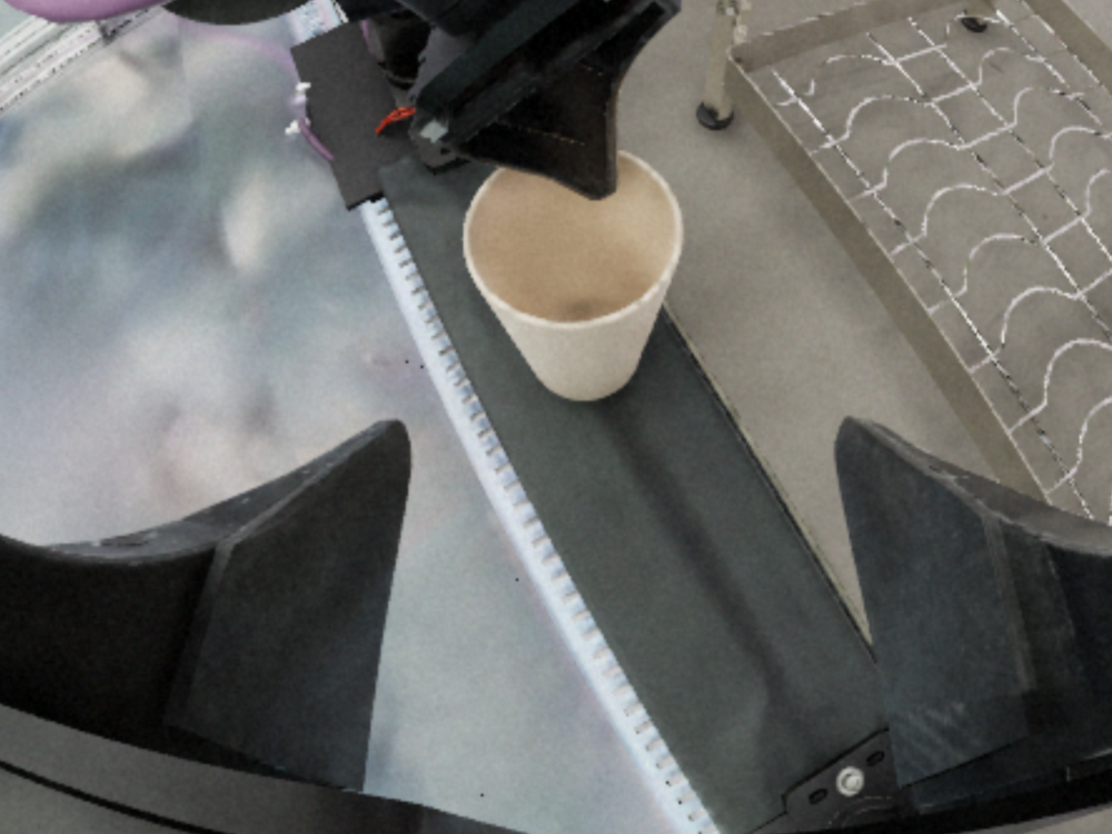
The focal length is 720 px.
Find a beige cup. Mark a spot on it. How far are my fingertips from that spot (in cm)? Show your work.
Where the fingertips would meet: at (623, 414), depth ≈ 14.1 cm
Beige cup: at (594, 284), depth ≈ 39.1 cm
Forward = object depth - fingertip depth = 39.1 - 14.1 = 25.0 cm
Right of the fingertips ≈ -2.2 cm
Down from the fingertips ≈ -5.1 cm
Distance = sqrt(forward^2 + right^2 + down^2) = sqrt(25.0^2 + (-2.2)^2 + (-5.1)^2) = 25.6 cm
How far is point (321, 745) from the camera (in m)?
0.09
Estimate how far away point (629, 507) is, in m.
0.37
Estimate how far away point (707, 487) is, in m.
0.37
